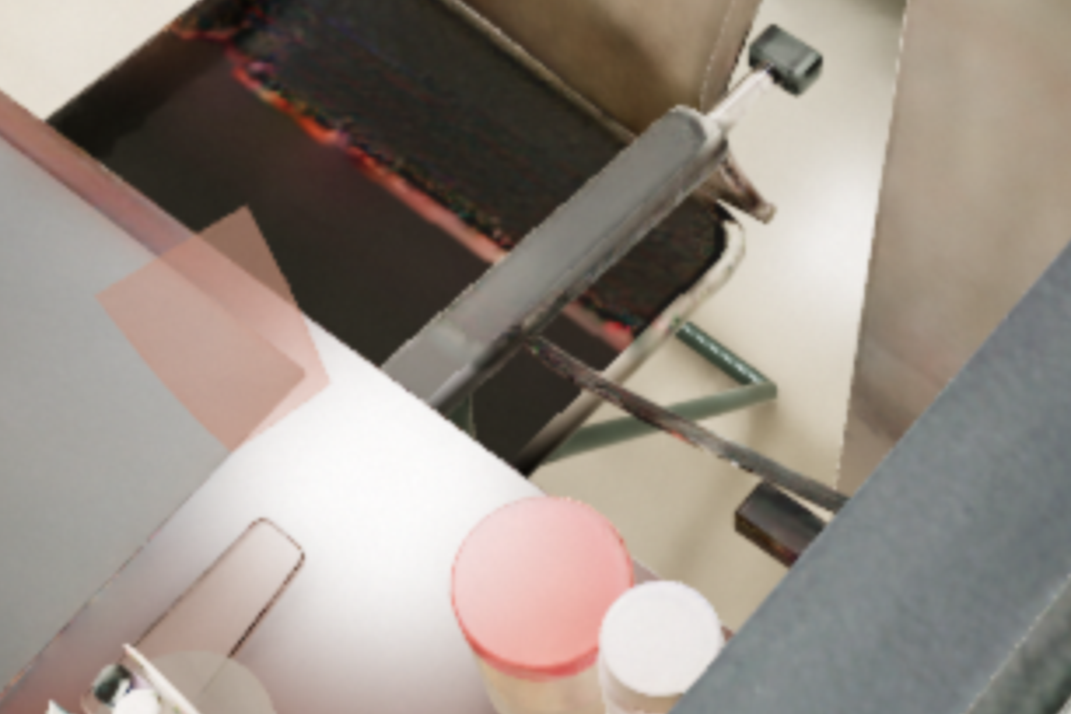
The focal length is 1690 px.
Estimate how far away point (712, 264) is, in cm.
122.9
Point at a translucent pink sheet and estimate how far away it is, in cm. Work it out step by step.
Pixel: (229, 285)
Edges: (158, 377), (293, 296)
Size in pixels = √((293 − 158)² + (377 − 296)²) = 157 px
Physical size ≈ 6.7 cm
Depth = focal length × physical size ÷ size in pixels = 1690 × 6.7 ÷ 157 = 72.1 cm
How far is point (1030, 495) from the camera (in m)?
0.362
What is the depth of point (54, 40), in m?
1.916
